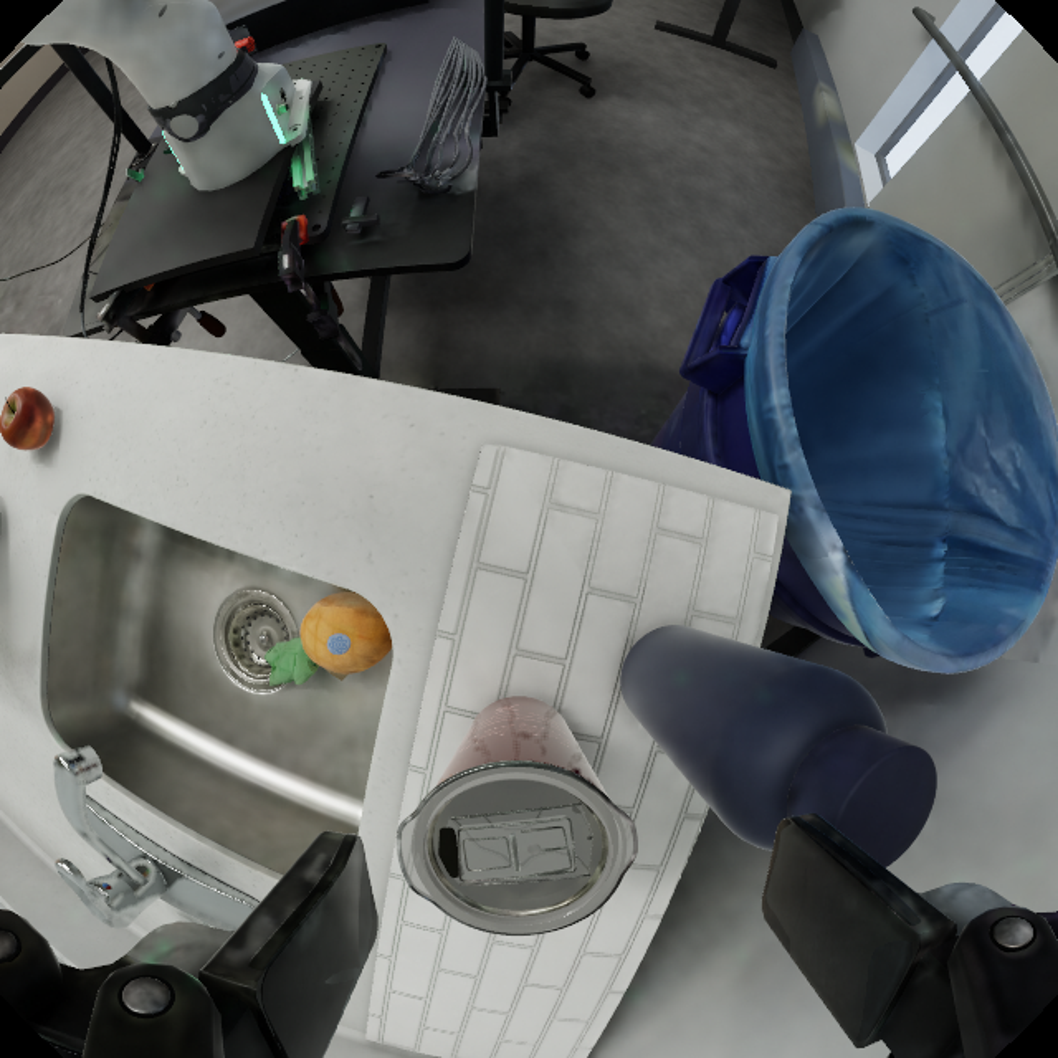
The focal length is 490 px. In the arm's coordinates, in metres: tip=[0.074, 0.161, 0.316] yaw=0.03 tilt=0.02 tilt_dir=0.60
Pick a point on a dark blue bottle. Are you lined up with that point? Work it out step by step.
Dark blue bottle: pixel (741, 691)
Going straight down, the gripper lands at: (533, 649)
Error right in the image ≈ 0.070 m
Error up in the image ≈ 0.007 m (measured in the arm's xy plane; from this camera angle, the point appears below the landing spot)
Image right, in the arm's axes = (cos(yaw), sin(yaw)) = (cos(0.03), sin(0.03)) = (1.000, 0.030)
Image up, in the arm's axes = (-sin(yaw), cos(yaw)) = (-0.030, 1.000)
Move = error right * image right + error up * image up = 0.070 * (1.000, 0.030) + 0.007 * (-0.030, 1.000) = (0.070, 0.009) m
New position = tip + move = (0.074, 0.161) + (0.070, 0.009) = (0.144, 0.170) m
Length of the move = sqrt(0.070^2 + 0.009^2) = 0.071 m
Lined up (within 0.02 m)? 0.071 >= 0.02, so no
